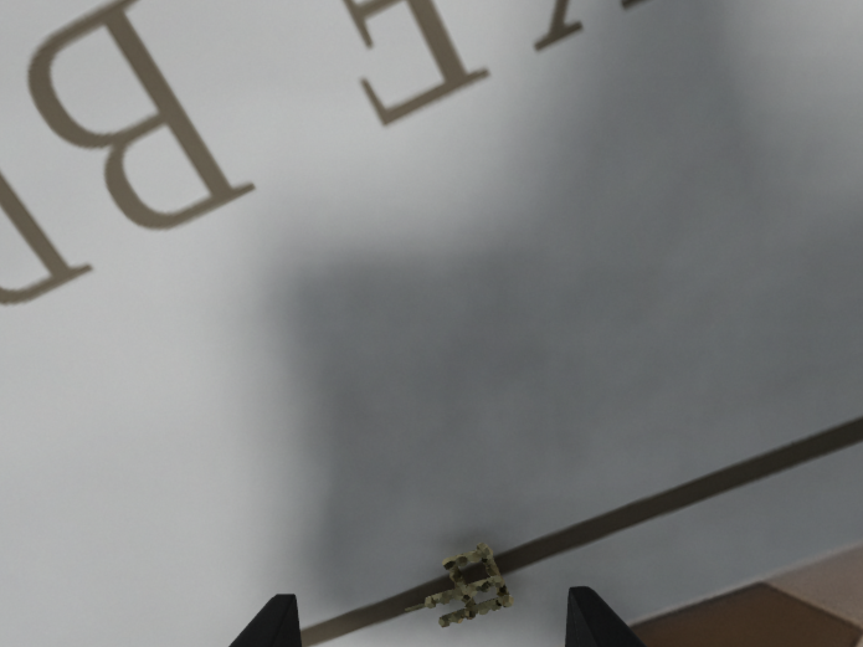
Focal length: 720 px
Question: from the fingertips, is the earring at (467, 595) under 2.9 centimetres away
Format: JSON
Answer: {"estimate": true}

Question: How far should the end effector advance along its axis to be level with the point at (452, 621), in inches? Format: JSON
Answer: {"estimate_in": 0.6}

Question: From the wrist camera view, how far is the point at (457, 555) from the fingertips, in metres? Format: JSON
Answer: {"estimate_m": 0.016}

